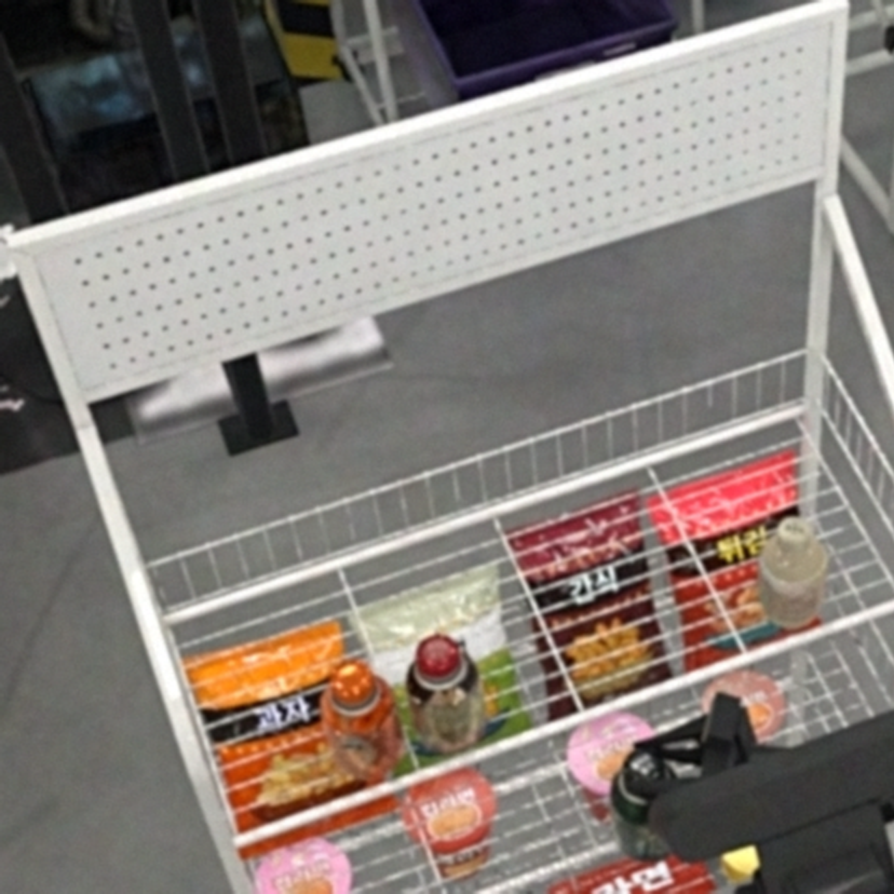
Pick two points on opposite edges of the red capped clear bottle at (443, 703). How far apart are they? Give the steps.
Physical size ≈ 6.7 cm
Edges: (410, 711), (484, 695)
Size in pixels = sqrt((484 - 410)^2 + (711 - 695)^2) = 76 px
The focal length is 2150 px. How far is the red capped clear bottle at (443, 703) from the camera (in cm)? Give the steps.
Depth = focal length * physical size / size in pixels = 2150 * 6.7 / 76 = 189.5 cm
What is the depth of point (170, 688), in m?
1.776
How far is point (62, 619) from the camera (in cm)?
304.9
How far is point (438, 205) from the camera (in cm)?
176.1
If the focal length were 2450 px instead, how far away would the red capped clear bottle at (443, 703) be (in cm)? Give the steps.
Depth = focal length * physical size / size in pixels = 2450 * 6.7 / 76 = 216.0 cm
